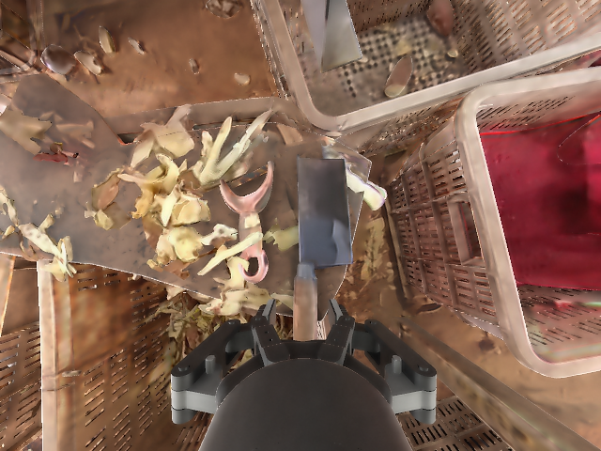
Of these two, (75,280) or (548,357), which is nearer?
(548,357)

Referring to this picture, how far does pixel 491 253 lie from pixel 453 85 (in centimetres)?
22.5

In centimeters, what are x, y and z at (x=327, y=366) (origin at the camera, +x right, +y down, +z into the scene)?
(1.0, 5.0, 7.5)

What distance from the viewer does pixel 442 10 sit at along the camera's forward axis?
52.5cm

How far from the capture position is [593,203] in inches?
14.10

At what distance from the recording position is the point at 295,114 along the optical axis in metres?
0.269

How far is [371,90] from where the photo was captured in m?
0.539

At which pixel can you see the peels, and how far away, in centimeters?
(166, 207), 23.2 centimeters

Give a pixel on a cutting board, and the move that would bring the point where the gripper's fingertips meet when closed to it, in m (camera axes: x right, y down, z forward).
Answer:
(34, 193), offset (-0.318, -0.121, 0.046)

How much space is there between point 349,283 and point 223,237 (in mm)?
380

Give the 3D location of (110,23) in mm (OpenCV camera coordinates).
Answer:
(-512, -545, 564)

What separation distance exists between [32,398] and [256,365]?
19.23 inches

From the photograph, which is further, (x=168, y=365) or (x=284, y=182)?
(x=168, y=365)

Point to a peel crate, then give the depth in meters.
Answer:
[69,353], 0.270 meters

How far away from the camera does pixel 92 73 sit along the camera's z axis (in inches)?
21.80

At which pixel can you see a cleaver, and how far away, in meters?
(317, 225), 0.244 meters

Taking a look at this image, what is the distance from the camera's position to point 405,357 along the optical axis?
11.6 cm

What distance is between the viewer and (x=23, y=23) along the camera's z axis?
52.9 cm

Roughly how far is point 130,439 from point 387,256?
0.584 metres

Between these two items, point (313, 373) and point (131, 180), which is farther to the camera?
point (131, 180)

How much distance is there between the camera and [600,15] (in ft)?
1.108
